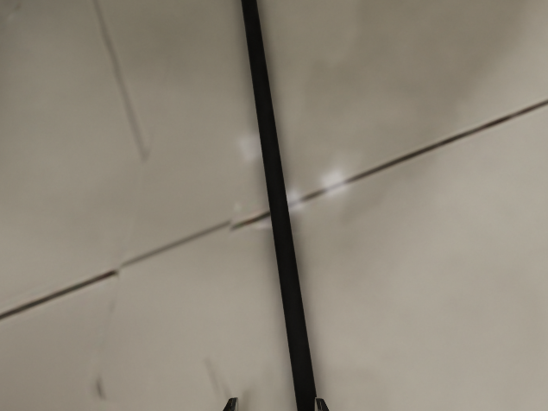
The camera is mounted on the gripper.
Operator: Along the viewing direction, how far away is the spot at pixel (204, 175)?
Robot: 17.9 cm.
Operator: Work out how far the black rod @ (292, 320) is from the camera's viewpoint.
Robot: 15.4 cm.
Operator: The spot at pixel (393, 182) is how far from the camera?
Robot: 17.7 cm.
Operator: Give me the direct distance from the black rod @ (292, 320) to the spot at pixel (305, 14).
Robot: 19.6 cm.
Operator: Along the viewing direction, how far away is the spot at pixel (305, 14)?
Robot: 20.1 cm.
